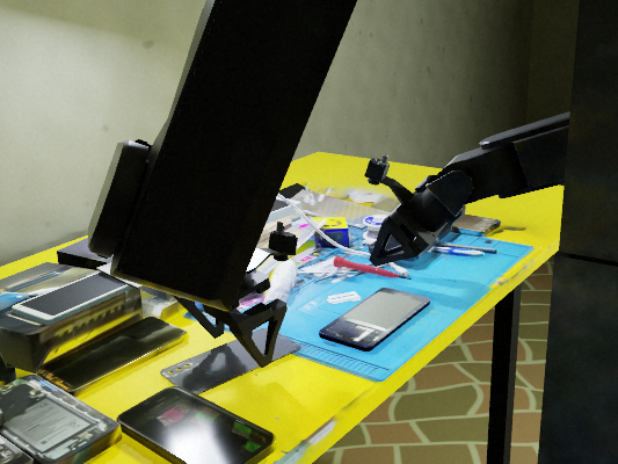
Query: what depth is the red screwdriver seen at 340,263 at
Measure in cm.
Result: around 111.3 cm
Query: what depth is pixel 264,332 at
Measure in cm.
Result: around 94.2 cm
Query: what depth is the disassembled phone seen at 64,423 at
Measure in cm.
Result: around 74.4 cm
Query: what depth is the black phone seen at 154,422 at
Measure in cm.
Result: around 75.1 cm
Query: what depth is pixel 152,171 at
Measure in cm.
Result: around 45.9 cm
